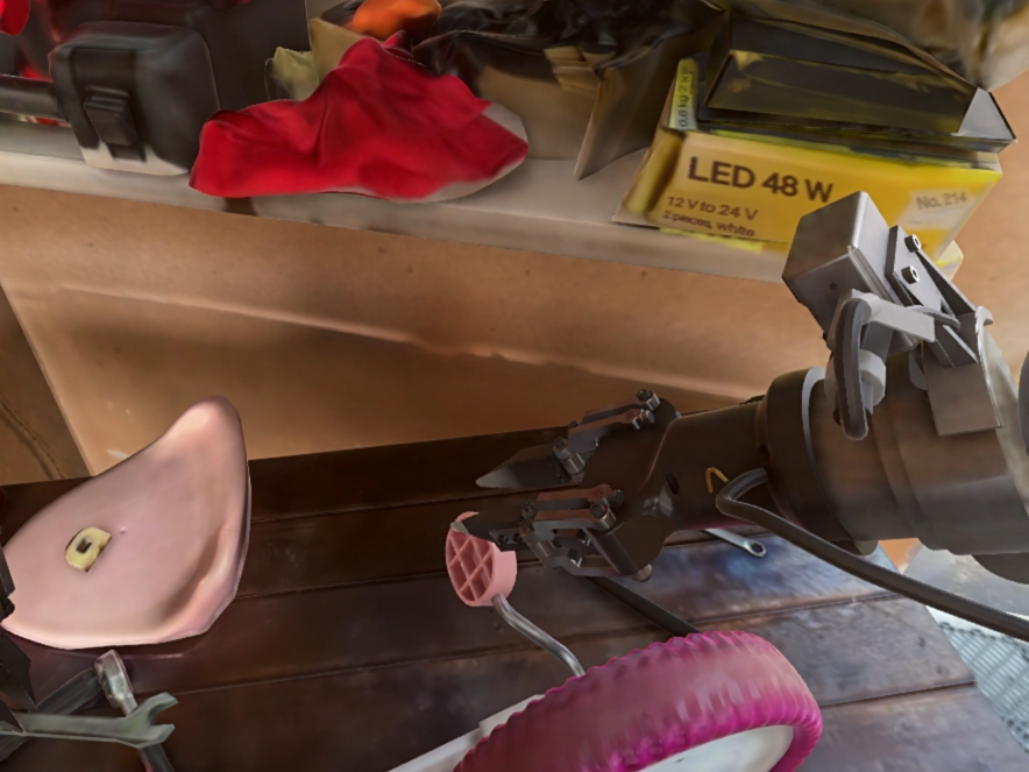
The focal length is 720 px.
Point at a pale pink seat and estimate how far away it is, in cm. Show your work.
Pixel: (154, 588)
Opposite edges: (26, 637), (250, 481)
Size in the image = √((250 − 26)² + (637 − 481)²) = 273 px
Physical size ≈ 22.3 cm
Distance = focal length × physical size / size in the image = 720 × 22.3 / 273 = 58.8 cm
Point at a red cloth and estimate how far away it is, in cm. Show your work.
Pixel: (380, 101)
Opposite edges: (219, 110), (521, 121)
Size in the image = √((521 − 219)² + (121 − 110)²) = 302 px
Physical size ≈ 22.3 cm
Distance = focal length × physical size / size in the image = 720 × 22.3 / 302 = 53.2 cm
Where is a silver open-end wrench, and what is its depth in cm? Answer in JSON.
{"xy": [135, 730], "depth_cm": 37.2}
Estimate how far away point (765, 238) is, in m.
0.48
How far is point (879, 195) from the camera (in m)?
0.44
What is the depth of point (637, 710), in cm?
33.3
